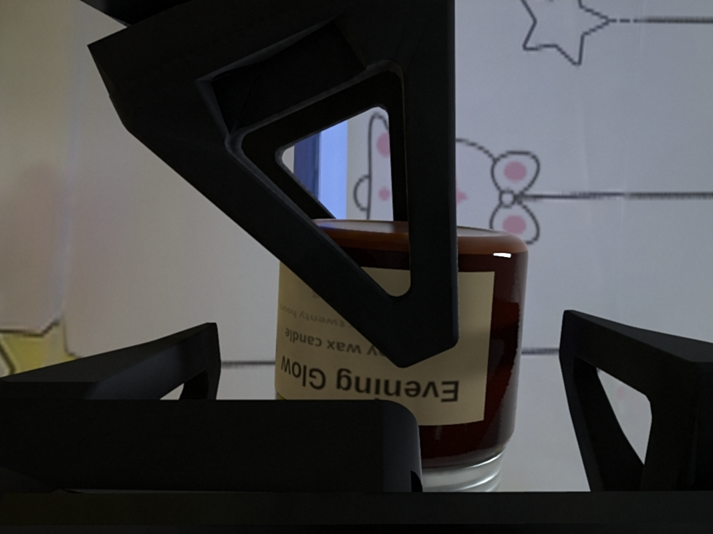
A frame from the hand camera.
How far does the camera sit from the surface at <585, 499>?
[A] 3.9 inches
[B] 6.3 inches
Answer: [A]
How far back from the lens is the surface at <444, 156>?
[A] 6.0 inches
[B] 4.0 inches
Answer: [A]
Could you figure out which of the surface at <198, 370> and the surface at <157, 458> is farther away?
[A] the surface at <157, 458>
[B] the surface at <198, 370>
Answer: [B]
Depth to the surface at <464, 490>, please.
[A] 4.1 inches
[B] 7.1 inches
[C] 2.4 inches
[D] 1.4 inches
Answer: [B]
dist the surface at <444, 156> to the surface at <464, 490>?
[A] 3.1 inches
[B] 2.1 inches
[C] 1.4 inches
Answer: [A]
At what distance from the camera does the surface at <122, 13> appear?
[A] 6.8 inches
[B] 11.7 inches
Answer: [A]
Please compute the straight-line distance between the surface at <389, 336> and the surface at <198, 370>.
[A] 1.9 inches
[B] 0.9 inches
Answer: [A]
